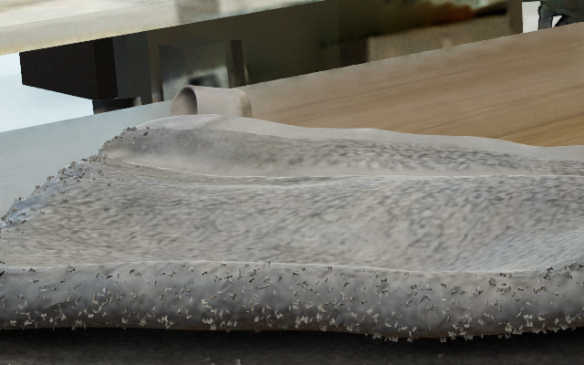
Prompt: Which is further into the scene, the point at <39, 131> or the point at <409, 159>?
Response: The point at <39, 131>

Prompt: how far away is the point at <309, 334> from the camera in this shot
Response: 378mm

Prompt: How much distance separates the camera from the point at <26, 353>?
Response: 376mm

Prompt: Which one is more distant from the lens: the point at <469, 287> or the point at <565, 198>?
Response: The point at <565, 198>

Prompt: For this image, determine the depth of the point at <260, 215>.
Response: 431mm

